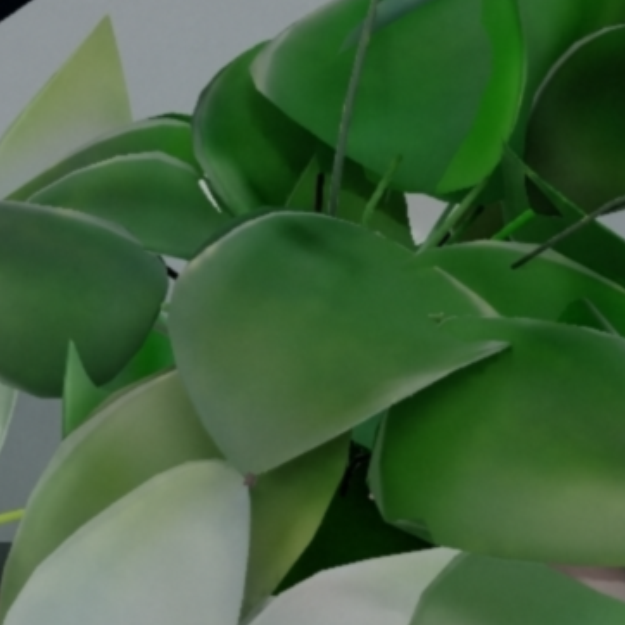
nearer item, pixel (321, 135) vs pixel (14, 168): Pixel (321, 135).
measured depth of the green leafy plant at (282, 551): 3.4 inches.
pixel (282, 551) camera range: 3.4 inches.
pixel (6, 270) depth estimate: 4.3 inches.
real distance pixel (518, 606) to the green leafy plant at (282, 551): 1.4 inches.
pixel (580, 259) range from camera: 4.8 inches.
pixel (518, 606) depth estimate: 4.4 inches.
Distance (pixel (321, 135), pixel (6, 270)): 1.8 inches.
